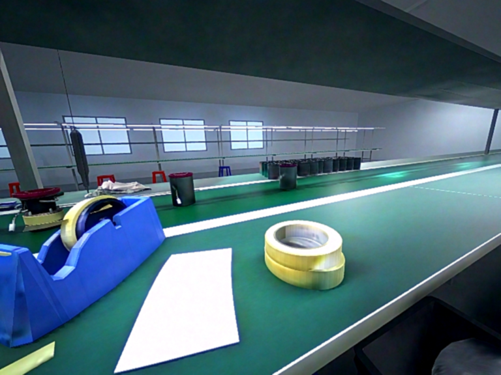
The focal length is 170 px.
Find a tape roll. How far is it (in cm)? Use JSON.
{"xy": [315, 261], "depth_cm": 19.9}
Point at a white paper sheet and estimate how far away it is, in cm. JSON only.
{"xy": [192, 319], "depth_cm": 17.5}
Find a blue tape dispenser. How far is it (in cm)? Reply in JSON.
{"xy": [70, 287], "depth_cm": 18.7}
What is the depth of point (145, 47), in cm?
58.3
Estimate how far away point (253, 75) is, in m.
0.837
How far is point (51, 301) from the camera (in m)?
0.171
